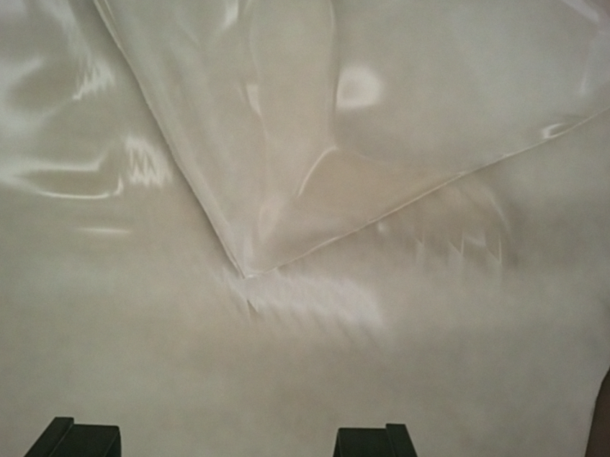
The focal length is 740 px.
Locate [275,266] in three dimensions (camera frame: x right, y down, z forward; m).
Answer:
(-0.014, 0.018, 0.356)

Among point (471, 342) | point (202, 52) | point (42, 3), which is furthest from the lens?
point (471, 342)

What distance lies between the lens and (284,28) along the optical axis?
33.1 cm

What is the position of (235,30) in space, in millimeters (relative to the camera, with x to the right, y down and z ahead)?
(-30, -85, 319)

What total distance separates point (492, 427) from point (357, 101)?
0.183 metres

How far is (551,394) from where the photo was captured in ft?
1.254

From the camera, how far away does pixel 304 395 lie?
1.256 ft

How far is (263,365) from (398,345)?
0.227 feet

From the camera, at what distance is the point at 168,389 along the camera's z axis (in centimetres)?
38.0

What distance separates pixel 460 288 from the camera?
36.4 centimetres

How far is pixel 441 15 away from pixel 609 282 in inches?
6.02

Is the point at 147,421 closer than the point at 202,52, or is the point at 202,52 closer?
the point at 202,52

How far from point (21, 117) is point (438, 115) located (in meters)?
0.198

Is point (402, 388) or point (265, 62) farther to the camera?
point (402, 388)

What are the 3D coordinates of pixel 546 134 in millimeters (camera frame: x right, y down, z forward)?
(112, -44, 344)

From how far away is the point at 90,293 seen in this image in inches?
14.44

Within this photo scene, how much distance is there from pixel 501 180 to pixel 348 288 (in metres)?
0.091

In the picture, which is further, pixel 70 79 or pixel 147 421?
pixel 147 421

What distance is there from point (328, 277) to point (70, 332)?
132 millimetres

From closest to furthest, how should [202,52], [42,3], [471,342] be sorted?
[202,52] < [42,3] < [471,342]

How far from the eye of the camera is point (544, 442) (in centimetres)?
38.9

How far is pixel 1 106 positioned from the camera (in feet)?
1.158

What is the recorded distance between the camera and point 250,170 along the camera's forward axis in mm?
335
